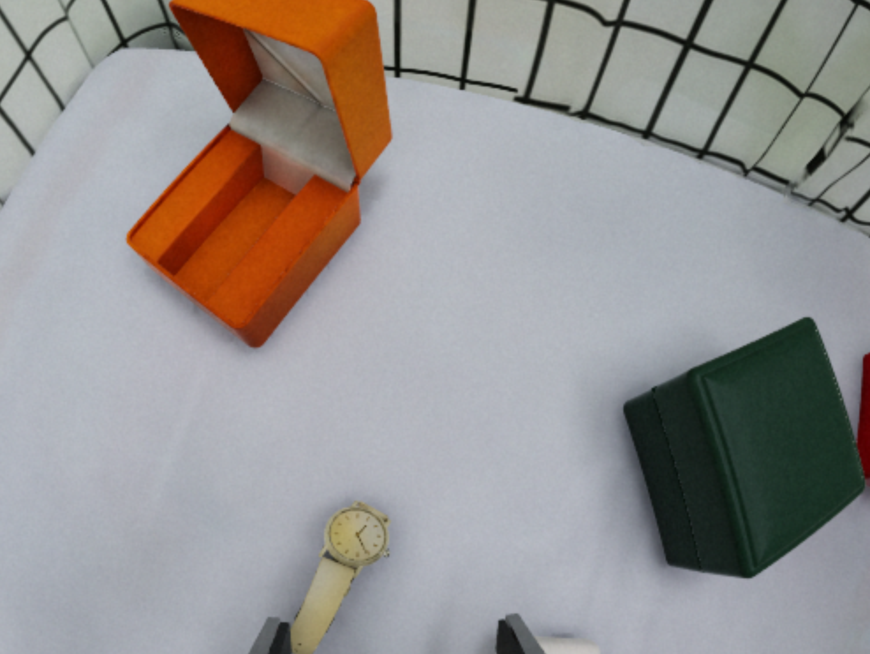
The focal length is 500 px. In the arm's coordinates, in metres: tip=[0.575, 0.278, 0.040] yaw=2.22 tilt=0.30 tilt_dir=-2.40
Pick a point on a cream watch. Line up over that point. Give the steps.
Cream watch: pixel (363, 547)
Spot straight below the gripper: (393, 580)
Gap right in the picture ≈ -0.014 m
Gap up in the picture ≈ 0.022 m
Picture right, in the arm's axes = (cos(yaw), sin(yaw)) = (cos(2.22), sin(2.22)) = (-0.605, 0.797)
Picture up, in the arm's axes = (-sin(yaw), cos(yaw)) = (-0.797, -0.605)
Move = gap right × picture right + gap up × picture up = -0.014 × (-0.605, 0.797) + 0.022 × (-0.797, -0.605) = (-0.009, -0.024) m
New position = tip + move = (0.575, 0.278) + (-0.009, -0.024) = (0.566, 0.254) m
Distance to move = √((-0.009)² + (-0.024)²) = 0.026 m
Lined up before moving (within 0.02 m)? 0.026 ≥ 0.02, so no
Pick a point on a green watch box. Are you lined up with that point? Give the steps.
Green watch box: pixel (744, 434)
Spot straight below the gripper: (393, 580)
Gap right in the picture ≈ 0.158 m
Gap up in the picture ≈ 0.058 m
Picture right, in the arm's axes = (cos(yaw), sin(yaw)) = (cos(2.22), sin(2.22)) = (-0.605, 0.797)
Picture up, in the arm's axes = (-sin(yaw), cos(yaw)) = (-0.797, -0.605)
Move = gap right × picture right + gap up × picture up = 0.158 × (-0.605, 0.797) + 0.058 × (-0.797, -0.605) = (-0.142, 0.091) m
New position = tip + move = (0.575, 0.278) + (-0.142, 0.091) = (0.433, 0.369) m
Distance to move = √((-0.142)² + 0.091²) = 0.169 m
Lined up (within 0.02 m)? 0.169 ≥ 0.02, so no
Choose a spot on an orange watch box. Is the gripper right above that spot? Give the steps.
Orange watch box: pixel (217, 214)
Spot straight below the gripper: (393, 580)
Gap right in the picture ≈ -0.108 m
Gap up in the picture ≈ 0.209 m
Picture right, in the arm's axes = (cos(yaw), sin(yaw)) = (cos(2.22), sin(2.22)) = (-0.605, 0.797)
Picture up, in the arm's axes = (-sin(yaw), cos(yaw)) = (-0.797, -0.605)
Move = gap right × picture right + gap up × picture up = -0.108 × (-0.605, 0.797) + 0.209 × (-0.797, -0.605) = (-0.101, -0.213) m
New position = tip + move = (0.575, 0.278) + (-0.101, -0.213) = (0.474, 0.065) m
Distance to move = √((-0.101)² + (-0.213)²) = 0.236 m
Lined up (within 0.02 m)? 0.236 ≥ 0.02, so no
